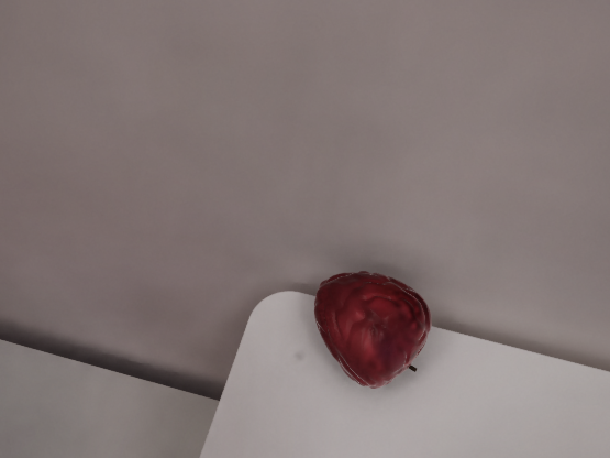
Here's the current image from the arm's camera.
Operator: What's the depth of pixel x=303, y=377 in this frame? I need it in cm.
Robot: Around 38.1 centimetres.
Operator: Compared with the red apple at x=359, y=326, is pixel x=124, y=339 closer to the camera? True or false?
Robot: False.
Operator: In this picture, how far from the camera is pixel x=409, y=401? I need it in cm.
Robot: Around 37.4 centimetres.
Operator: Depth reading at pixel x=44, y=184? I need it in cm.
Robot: Around 42.1 centimetres.
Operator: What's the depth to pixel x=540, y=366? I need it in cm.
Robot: Around 39.0 centimetres.
